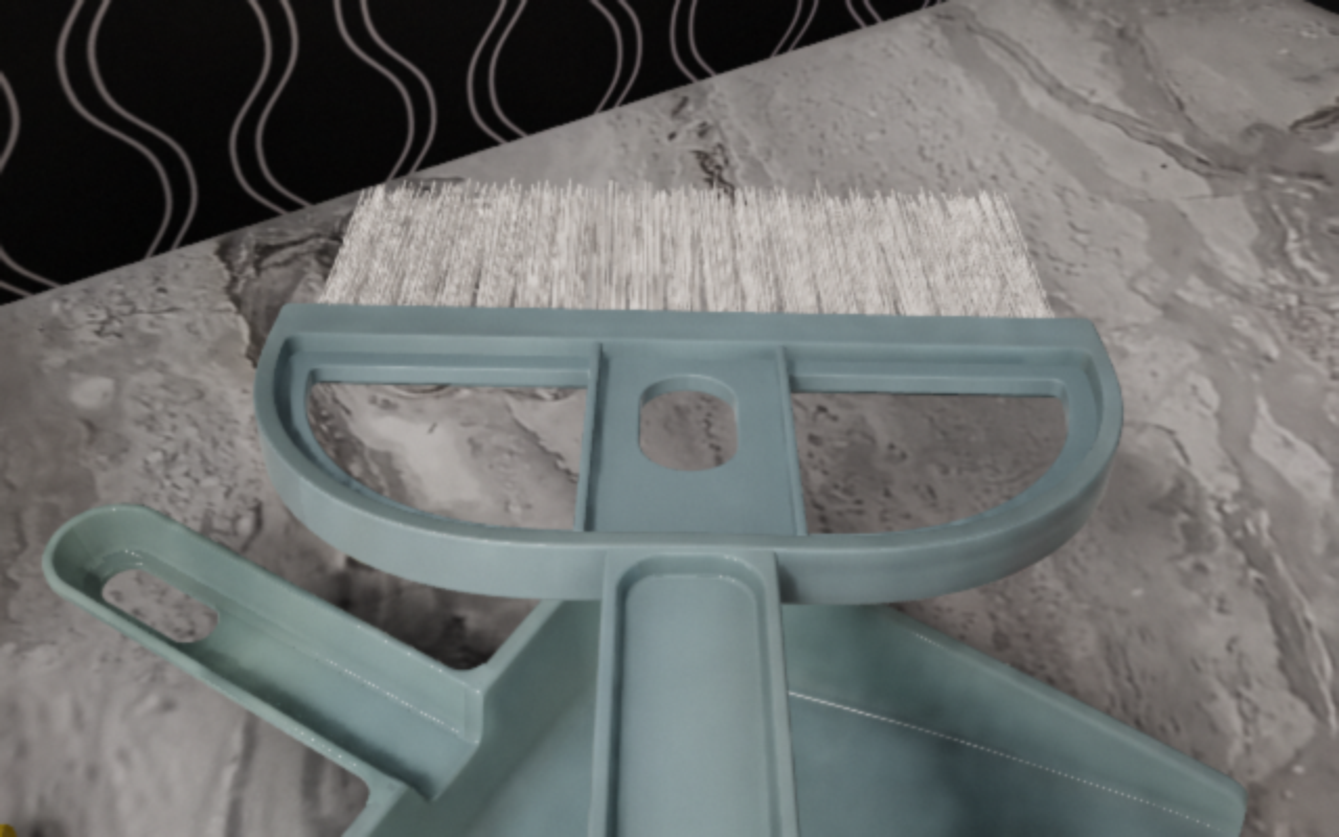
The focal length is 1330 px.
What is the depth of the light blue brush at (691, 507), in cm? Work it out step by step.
Physical size ≈ 8.8 cm
Endpoints: (288, 507), (1095, 507)
Apparent size = 1095 − 288 = 807 px
Distance = focal length × physical size ÷ apparent size = 1330 × 8.8 ÷ 807 = 14.5 cm
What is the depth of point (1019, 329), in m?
0.17
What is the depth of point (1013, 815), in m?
0.21
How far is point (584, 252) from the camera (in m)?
0.19
